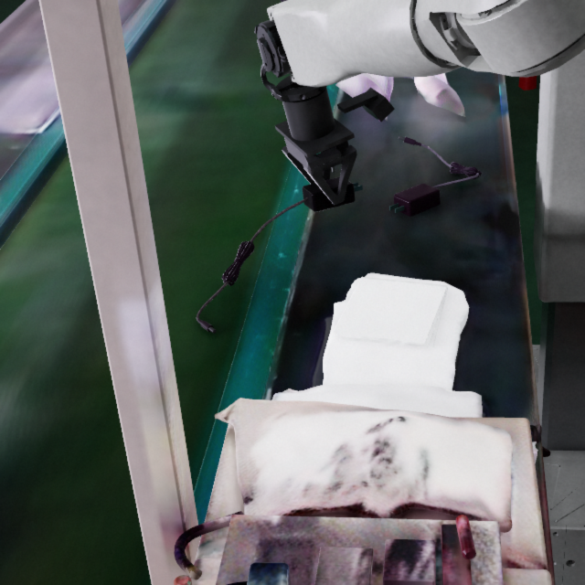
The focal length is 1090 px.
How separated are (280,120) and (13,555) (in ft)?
3.466

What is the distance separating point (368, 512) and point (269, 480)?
0.331 ft

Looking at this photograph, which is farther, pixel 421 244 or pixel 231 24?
pixel 231 24

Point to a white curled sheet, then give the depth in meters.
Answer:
(430, 85), 1.845 meters

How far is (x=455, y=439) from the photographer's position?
37.37 inches

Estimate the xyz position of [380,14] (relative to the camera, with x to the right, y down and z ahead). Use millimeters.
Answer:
(84, -264, 1032)

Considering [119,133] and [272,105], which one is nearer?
[119,133]

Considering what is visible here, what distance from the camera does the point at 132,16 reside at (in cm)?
246.5

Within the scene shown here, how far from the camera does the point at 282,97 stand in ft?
4.292

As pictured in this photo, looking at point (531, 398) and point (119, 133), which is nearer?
point (119, 133)

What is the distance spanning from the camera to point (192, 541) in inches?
36.06

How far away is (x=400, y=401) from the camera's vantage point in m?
1.119

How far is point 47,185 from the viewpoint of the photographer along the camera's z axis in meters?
1.760

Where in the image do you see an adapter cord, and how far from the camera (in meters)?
[249, 247], 1.410 meters

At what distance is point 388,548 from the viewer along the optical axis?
0.778 metres

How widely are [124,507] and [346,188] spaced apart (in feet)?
1.720

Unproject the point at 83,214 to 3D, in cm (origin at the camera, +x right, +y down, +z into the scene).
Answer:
(-14.2, -5.3, 74.1)

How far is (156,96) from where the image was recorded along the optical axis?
2.057 metres

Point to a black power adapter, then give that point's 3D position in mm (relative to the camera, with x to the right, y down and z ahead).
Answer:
(319, 196), at (35, -122, 1393)

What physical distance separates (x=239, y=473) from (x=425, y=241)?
2.099 feet
